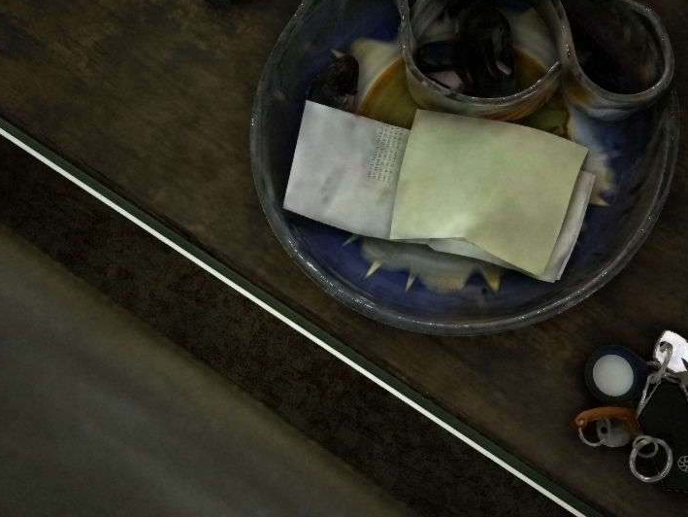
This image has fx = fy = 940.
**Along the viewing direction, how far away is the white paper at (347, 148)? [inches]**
25.0

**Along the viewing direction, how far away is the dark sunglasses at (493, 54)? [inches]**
25.3

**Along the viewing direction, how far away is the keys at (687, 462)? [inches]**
22.3

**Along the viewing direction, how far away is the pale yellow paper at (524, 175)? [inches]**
24.2

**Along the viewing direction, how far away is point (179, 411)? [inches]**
35.0

